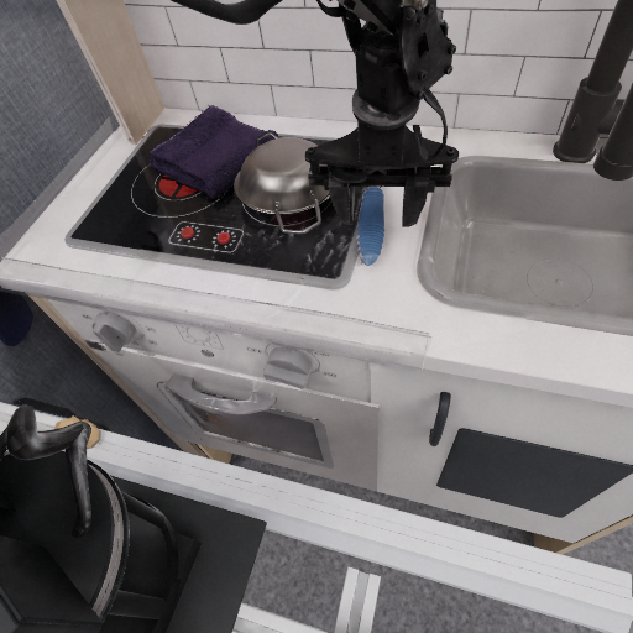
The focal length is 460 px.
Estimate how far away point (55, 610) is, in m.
0.148
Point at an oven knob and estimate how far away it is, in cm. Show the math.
Pixel: (296, 372)
Opposite edges: (267, 359), (309, 373)
Size in pixels = √((309 − 267)² + (373 − 359)²) = 44 px
Real size ≈ 3.8 cm
Depth = focal length × real size / size in pixels = 460 × 3.8 / 44 = 39.7 cm
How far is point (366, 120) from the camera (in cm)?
26.7
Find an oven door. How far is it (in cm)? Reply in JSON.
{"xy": [268, 419], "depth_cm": 56.3}
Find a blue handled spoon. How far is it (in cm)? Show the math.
Pixel: (367, 234)
Opposite edges: (357, 226), (384, 226)
Size in pixels = 384 − 357 = 27 px
Real size ≈ 2.3 cm
Depth = focal length × real size / size in pixels = 460 × 2.3 / 27 = 39.2 cm
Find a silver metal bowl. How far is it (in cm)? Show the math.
Pixel: (260, 178)
Opposite edges: (244, 161), (325, 201)
Size in pixels = √((325 − 244)² + (201 − 161)²) = 90 px
Real size ≈ 8.1 cm
Depth = focal length × real size / size in pixels = 460 × 8.1 / 90 = 41.4 cm
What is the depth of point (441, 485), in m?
0.578
